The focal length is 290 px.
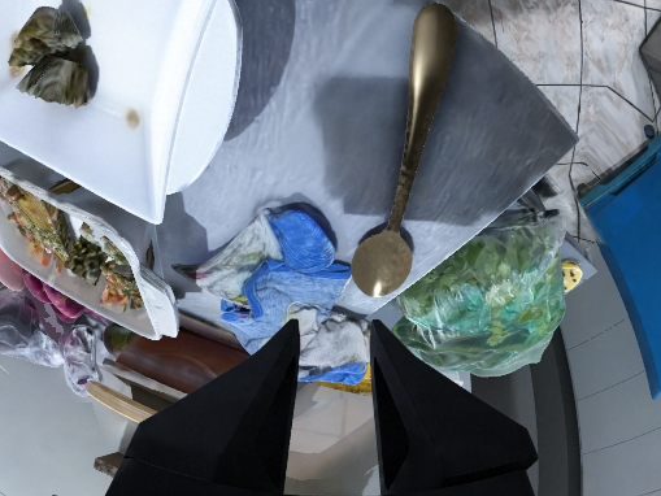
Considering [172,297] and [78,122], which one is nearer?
[78,122]

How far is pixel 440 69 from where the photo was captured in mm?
96

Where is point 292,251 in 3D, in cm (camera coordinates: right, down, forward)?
(-2.3, 0.2, 17.4)

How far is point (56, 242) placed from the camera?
207 millimetres

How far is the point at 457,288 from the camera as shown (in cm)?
26.6

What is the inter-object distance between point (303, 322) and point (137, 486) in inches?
8.33

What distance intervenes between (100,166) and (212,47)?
0.100 m

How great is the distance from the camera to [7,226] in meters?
0.194

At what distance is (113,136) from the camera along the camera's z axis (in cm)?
11.8

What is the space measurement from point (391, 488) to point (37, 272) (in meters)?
0.399

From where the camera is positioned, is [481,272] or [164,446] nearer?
[164,446]

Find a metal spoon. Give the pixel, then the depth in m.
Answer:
(439,33), 0.086 m

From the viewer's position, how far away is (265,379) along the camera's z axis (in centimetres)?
6.2

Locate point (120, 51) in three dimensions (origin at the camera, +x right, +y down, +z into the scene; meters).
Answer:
(-0.108, -0.101, 0.097)

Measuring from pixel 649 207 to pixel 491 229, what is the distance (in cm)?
120.2

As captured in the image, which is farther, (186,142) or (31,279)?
(31,279)

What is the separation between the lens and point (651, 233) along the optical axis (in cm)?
62.9

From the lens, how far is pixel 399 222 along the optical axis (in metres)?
0.150
